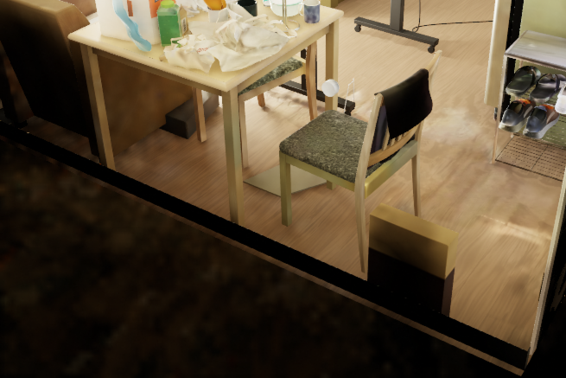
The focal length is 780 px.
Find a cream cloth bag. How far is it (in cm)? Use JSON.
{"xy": [202, 60], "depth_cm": 311.9}
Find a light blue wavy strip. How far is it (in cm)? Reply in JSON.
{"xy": [142, 43], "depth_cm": 327.2}
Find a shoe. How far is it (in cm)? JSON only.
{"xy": [537, 124], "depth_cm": 373.3}
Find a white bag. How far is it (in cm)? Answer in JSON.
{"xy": [252, 41], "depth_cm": 327.4}
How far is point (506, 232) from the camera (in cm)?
353.4
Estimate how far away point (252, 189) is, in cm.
380.6
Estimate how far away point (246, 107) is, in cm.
446.7
